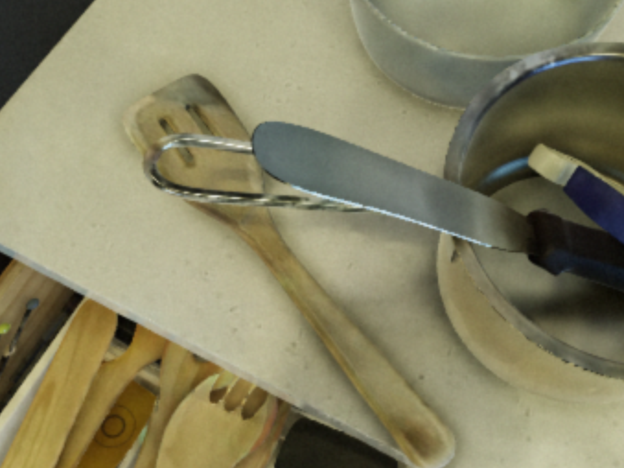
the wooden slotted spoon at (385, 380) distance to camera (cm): 35
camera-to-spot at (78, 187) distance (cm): 43
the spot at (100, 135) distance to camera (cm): 44
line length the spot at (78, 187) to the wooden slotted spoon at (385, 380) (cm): 23
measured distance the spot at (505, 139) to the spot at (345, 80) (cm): 13
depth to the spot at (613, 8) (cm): 38
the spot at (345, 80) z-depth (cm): 45
